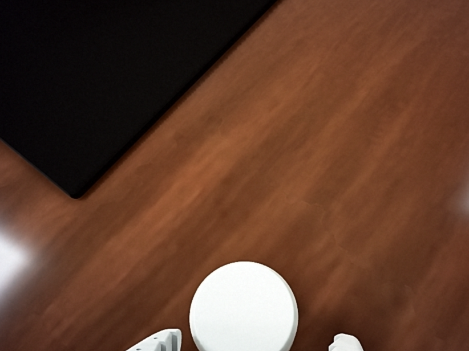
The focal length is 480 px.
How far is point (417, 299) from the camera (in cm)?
23.7
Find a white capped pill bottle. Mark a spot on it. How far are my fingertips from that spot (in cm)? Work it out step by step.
Where the fingertips would meet: at (225, 334), depth ≈ 17.6 cm
White capped pill bottle: at (256, 300), depth ≈ 18.0 cm
Forward = object depth − fingertip depth = 18.0 − 17.6 = 0.4 cm
Right of the fingertips ≈ 1.2 cm
Down from the fingertips ≈ -1.1 cm
Straight-line distance = √(forward² + right² + down²) = √(0.4² + 1.2² + (-1.1)²) = 1.7 cm
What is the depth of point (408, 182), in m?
0.265
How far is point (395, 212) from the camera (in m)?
0.257
